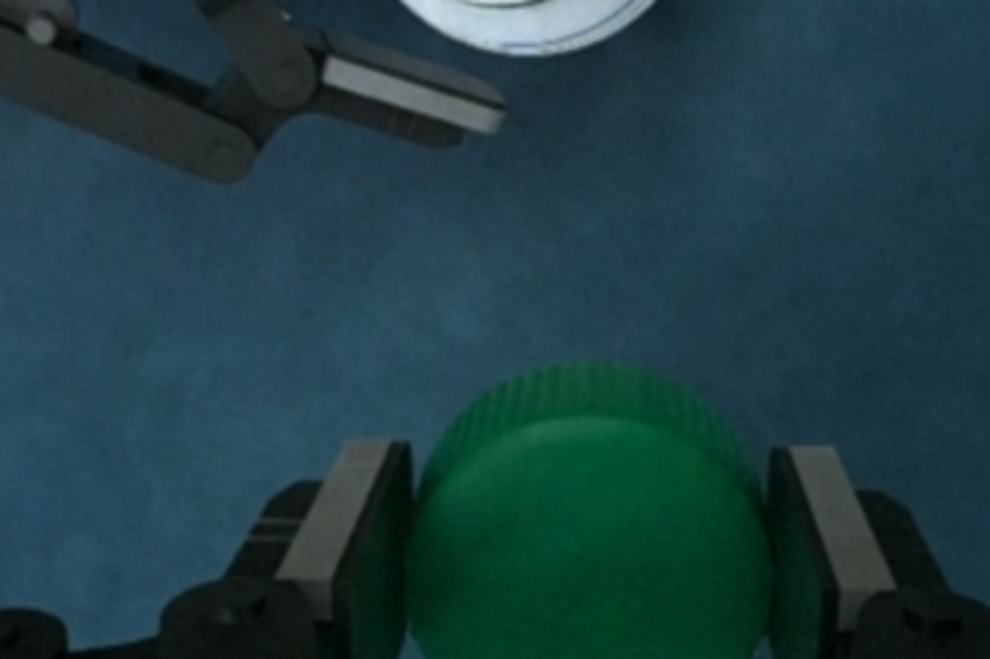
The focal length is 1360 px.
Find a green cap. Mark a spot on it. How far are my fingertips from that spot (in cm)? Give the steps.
Where the fingertips would meet: at (588, 540), depth ~ 15.2 cm
Green cap: at (580, 494), depth ~ 14.3 cm
Ahead = object depth - fingertip depth = 14.3 - 15.2 = -0.9 cm
Right of the fingertips ~ -0.1 cm
Down from the fingertips ~ -0.6 cm
Distance = sqrt(ahead**2 + right**2 + down**2) = sqrt((-0.9)**2 + (-0.1)**2 + (-0.6)**2) = 1.1 cm
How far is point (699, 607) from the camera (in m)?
0.146
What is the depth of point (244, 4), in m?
0.249
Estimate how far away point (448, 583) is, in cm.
14.6
